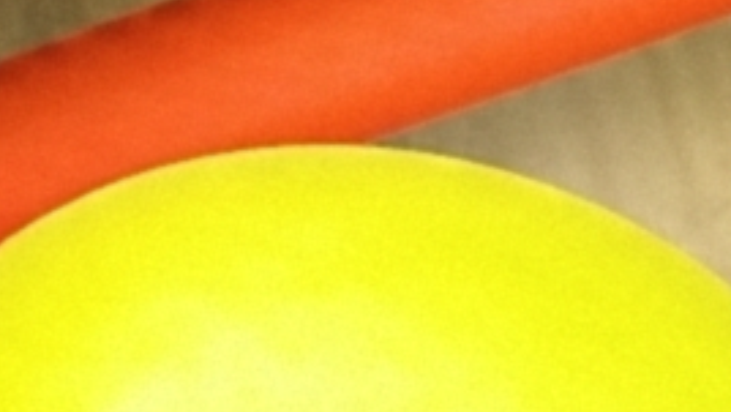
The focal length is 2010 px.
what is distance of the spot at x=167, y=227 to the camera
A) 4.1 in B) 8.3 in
A
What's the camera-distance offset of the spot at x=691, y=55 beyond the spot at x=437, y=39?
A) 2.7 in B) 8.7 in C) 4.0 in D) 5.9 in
A
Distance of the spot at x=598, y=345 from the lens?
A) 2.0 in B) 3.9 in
B
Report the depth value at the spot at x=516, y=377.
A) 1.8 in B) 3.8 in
B
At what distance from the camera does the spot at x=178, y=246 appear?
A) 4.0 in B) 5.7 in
A
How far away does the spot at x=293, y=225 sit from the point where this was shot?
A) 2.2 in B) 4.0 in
B
